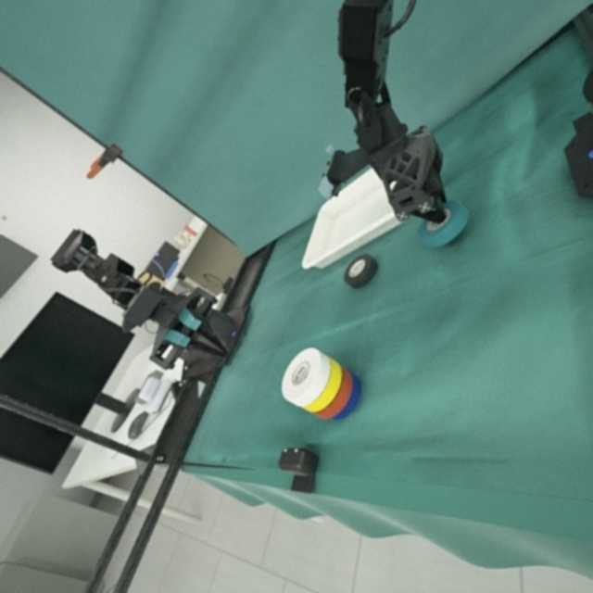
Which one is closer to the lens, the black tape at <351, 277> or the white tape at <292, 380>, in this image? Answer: white tape
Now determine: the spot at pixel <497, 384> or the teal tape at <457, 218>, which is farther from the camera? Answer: teal tape at <457, 218>
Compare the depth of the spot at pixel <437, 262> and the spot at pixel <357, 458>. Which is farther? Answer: spot at pixel <437, 262>
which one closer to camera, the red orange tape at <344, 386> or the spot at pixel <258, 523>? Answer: red orange tape at <344, 386>
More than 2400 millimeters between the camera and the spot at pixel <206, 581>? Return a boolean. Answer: False
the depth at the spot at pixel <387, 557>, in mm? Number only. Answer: 1110
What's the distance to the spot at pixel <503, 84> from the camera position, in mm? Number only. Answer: 676
